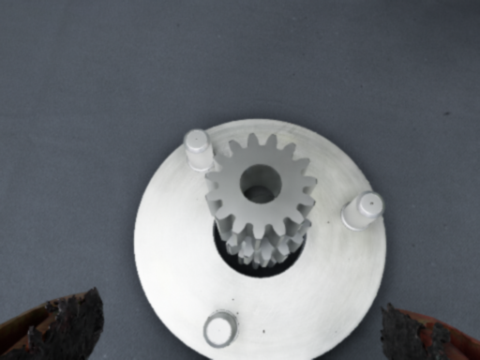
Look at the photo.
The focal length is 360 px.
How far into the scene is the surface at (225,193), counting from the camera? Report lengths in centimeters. The surface at (225,193) has a depth from the camera of 13.5 centimeters.
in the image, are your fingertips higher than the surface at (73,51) No.
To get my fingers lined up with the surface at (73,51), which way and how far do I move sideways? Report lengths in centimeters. The side offset from the fingertips to the surface at (73,51) works out to 11.5 centimeters left.
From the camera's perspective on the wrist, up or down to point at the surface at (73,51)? For the fingers to point right at the surface at (73,51), the wrist-cam view says move up.
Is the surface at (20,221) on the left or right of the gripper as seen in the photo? The surface at (20,221) lies to the gripper's left.
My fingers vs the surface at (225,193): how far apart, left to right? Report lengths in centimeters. In the left-right direction, the surface at (225,193) is displaced from the claw by 0.7 centimeters left.
